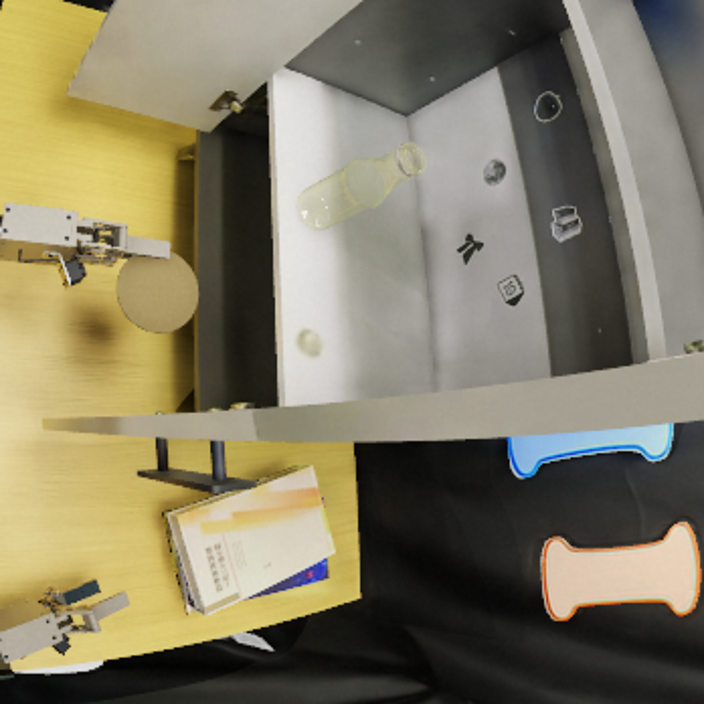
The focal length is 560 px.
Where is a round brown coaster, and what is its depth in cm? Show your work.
Position in the image: (148, 302)
Edge pixels: (117, 292), (198, 292)
Apparent span = 198 − 117 = 81 px
True span ≈ 9.6 cm
Distance from the camera = focal length × true span / apparent span = 560 × 9.6 / 81 = 66.4 cm
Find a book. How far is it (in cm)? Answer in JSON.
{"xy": [266, 535], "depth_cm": 81.7}
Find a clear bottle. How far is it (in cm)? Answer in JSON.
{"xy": [332, 209], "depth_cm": 67.2}
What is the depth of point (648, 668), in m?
0.69
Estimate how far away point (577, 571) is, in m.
0.78
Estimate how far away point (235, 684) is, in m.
1.11
